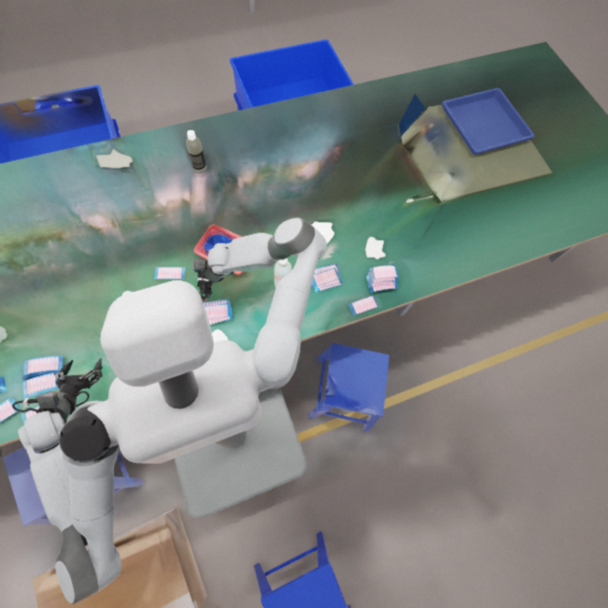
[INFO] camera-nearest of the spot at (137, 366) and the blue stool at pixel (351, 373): the spot at (137, 366)
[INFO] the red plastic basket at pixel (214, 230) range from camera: 167.4 cm
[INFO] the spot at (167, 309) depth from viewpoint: 56.3 cm
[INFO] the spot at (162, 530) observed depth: 174.9 cm
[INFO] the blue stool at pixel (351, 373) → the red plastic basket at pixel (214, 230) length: 89.5 cm
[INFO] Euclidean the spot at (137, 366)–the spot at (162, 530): 154.3 cm
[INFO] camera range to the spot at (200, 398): 85.2 cm
